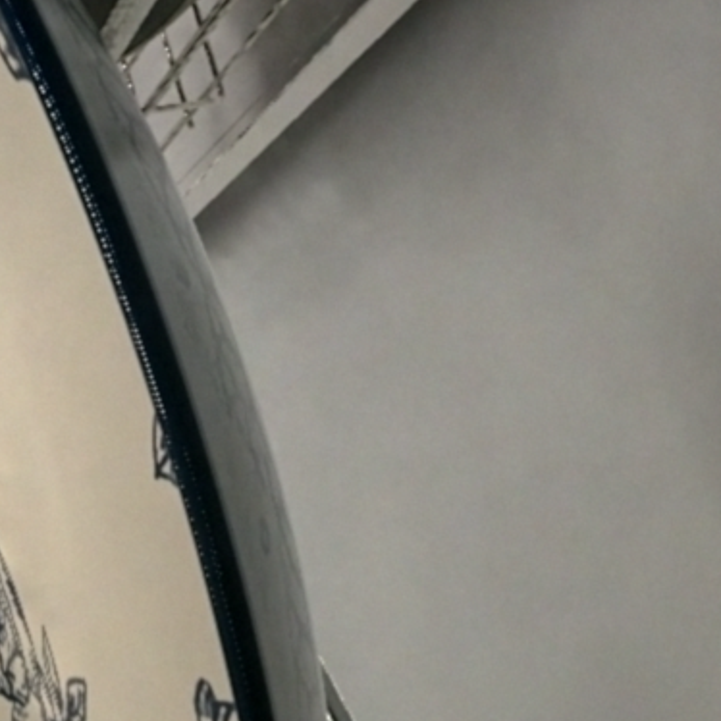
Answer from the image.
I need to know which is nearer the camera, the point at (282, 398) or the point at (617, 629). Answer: That would be the point at (617, 629).
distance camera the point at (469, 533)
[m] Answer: Somewhere near 0.515m.
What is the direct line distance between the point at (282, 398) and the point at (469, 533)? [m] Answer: I'd say 0.171m.
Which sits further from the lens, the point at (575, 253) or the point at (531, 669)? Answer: The point at (531, 669) sits farther back.
